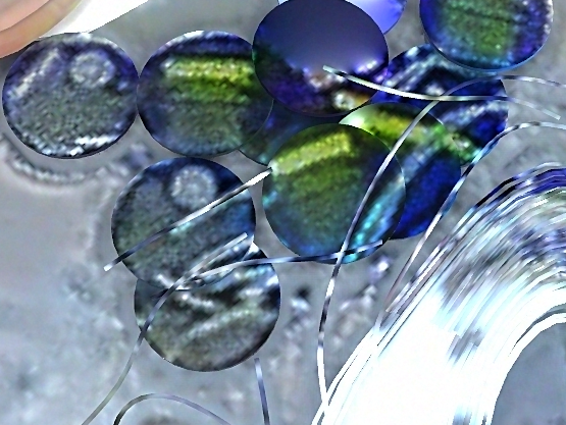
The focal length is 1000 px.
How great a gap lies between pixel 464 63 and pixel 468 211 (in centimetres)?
3.7

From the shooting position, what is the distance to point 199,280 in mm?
223

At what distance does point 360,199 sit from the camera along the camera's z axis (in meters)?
0.228

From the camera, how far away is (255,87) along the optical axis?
0.782 feet

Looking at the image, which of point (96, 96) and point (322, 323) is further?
point (96, 96)

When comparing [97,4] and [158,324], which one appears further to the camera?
[97,4]

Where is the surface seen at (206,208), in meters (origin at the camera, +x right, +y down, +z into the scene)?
(-0.017, -0.001, 0.227)

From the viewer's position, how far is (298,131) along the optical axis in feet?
0.780

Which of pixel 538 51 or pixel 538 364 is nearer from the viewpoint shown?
pixel 538 364

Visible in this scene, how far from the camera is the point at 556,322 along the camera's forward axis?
0.222m

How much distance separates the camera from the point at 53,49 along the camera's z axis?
0.807 ft

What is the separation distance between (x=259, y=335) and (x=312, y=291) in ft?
0.053

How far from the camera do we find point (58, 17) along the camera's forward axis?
23.9 cm

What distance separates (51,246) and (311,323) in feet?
0.206

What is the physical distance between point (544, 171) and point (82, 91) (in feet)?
0.368

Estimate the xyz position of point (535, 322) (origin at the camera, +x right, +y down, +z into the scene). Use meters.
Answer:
(0.057, 0.025, 0.224)

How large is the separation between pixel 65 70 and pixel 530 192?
11.5cm

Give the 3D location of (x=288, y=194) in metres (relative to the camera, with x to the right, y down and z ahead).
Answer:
(0.001, -0.004, 0.229)

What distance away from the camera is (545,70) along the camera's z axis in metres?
0.244

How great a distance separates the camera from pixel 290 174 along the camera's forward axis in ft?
0.755

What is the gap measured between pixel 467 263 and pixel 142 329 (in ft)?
0.240
